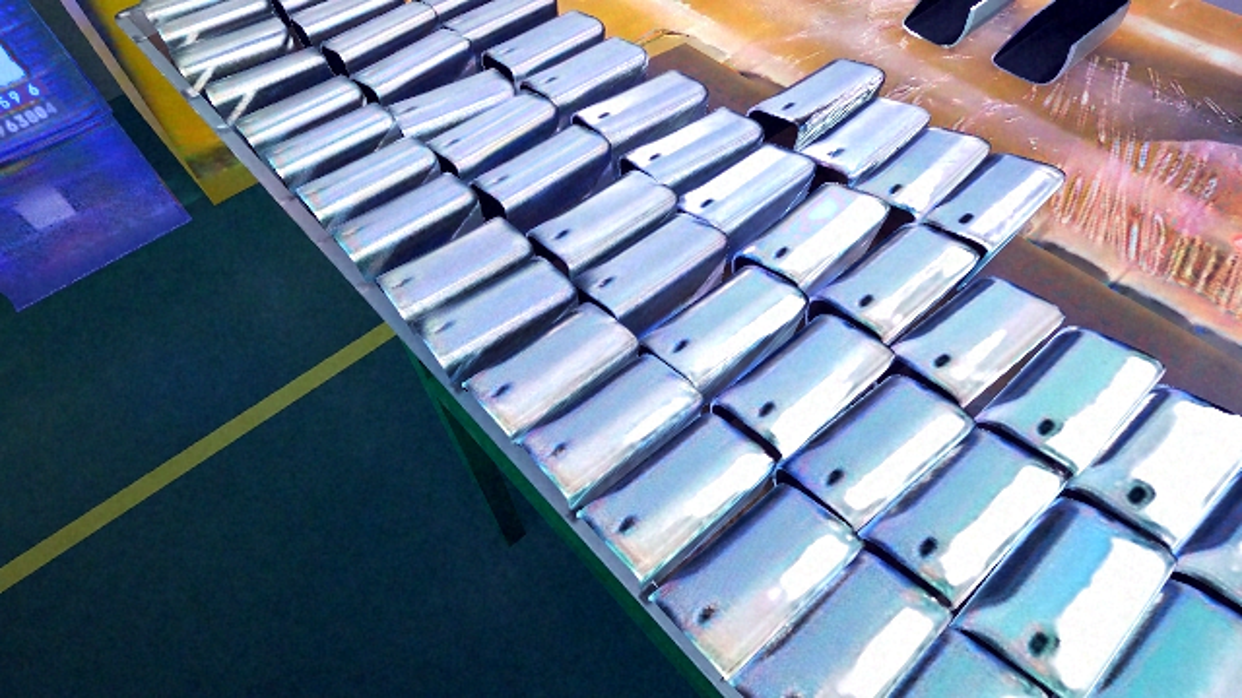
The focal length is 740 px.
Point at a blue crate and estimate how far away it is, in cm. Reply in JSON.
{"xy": [70, 198], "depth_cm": 134.3}
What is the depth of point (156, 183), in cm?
142.9
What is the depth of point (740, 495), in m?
0.26
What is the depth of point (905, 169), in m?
0.35
